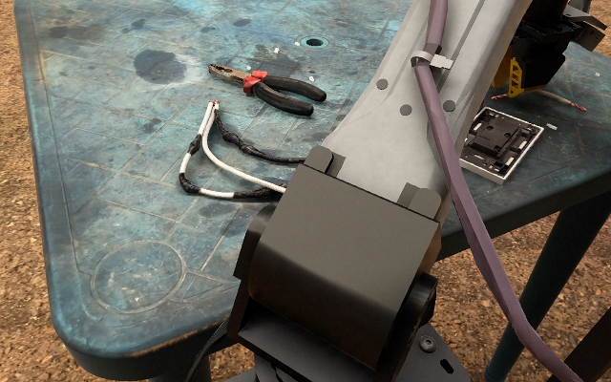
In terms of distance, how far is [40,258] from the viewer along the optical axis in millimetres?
1306

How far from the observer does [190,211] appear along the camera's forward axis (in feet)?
1.389

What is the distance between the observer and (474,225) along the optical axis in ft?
0.594

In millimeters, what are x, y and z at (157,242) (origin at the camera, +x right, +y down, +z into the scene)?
(-128, 44, 395)

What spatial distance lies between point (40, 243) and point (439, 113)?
1440 mm

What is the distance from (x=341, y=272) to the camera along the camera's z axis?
0.612 feet

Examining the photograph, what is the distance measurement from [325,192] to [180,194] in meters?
0.274

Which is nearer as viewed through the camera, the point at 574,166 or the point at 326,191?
the point at 326,191

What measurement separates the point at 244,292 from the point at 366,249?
0.229 ft

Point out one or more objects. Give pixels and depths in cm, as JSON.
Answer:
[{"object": "long white cable", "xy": [265, 183], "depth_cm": 42.9}, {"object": "pliers", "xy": [259, 79], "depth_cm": 57.3}, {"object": "black taped white wires", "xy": [229, 136], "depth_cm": 49.7}]

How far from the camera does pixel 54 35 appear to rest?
68.4 cm

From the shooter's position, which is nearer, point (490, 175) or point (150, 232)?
point (150, 232)

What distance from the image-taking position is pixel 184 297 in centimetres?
35.5

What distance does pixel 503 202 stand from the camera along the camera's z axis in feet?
1.469

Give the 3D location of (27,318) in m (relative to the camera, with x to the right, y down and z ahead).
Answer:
(-0.704, 0.323, 1.162)

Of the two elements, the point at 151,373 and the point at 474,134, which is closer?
the point at 151,373

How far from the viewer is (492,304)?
125.4cm

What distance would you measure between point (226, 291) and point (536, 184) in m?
0.329
